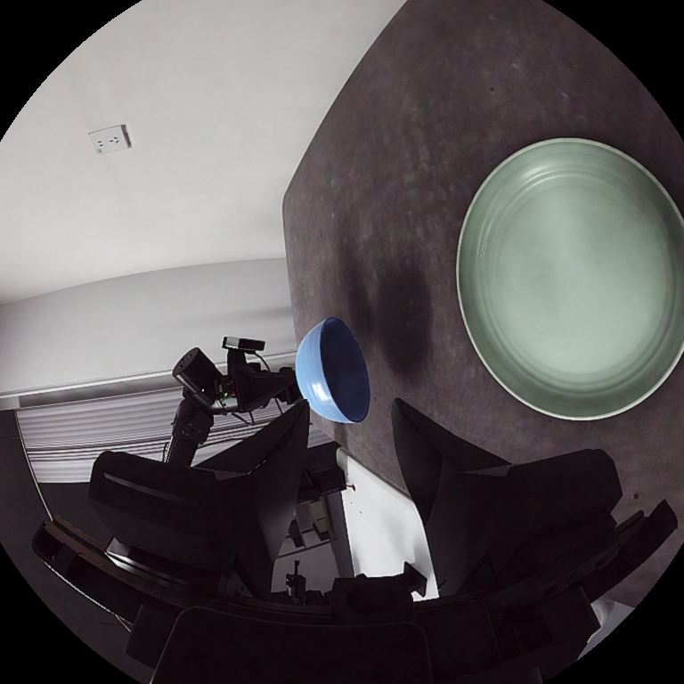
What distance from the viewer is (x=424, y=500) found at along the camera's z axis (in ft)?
0.247

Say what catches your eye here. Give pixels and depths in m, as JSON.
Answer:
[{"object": "green plate", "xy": [590, 329], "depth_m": 0.138}, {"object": "blue bowl", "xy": [337, 375], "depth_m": 0.397}]

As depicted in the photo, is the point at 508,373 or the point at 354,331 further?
the point at 354,331

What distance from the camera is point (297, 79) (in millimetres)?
343

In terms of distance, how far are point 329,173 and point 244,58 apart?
299 millimetres

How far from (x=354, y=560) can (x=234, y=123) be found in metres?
1.207

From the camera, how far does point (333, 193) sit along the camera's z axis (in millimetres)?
485

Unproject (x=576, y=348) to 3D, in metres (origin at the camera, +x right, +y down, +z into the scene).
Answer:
(0.173, 0.005, 0.150)

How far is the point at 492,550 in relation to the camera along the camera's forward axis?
1.40 inches

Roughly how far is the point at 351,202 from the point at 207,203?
610mm

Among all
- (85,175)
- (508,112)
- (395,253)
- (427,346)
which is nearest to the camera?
(508,112)

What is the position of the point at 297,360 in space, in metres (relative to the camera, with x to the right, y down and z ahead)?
(-0.052, 0.021, 0.310)

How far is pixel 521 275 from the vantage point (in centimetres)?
18.7

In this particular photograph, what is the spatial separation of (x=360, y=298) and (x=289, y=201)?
1.680 ft

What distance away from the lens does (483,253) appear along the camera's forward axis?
8.44 inches

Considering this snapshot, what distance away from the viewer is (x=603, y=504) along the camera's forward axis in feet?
0.087

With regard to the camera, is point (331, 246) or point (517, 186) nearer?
point (517, 186)

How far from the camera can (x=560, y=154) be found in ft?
0.382
